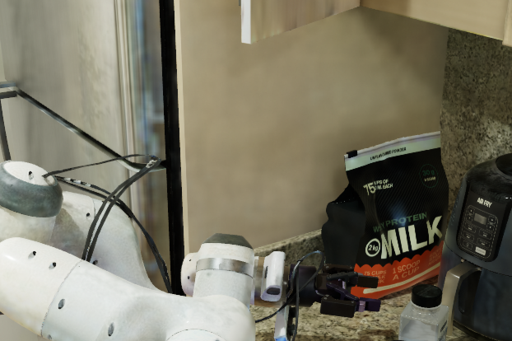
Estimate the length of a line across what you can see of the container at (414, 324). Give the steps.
Physical size ≈ 9.0 cm
Opposite edges: (399, 330), (446, 335)
Apparent size = √((446 - 399)² + (335 - 330)²) = 47 px
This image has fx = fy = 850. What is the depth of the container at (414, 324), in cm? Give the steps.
Distance = focal length · physical size / apparent size = 850 · 9.0 / 47 = 162.8 cm
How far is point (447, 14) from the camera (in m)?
1.505
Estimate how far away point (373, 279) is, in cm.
155.0
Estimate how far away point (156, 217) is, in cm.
165.2
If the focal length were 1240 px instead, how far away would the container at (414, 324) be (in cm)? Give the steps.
Distance = focal length · physical size / apparent size = 1240 · 9.0 / 47 = 237.4 cm
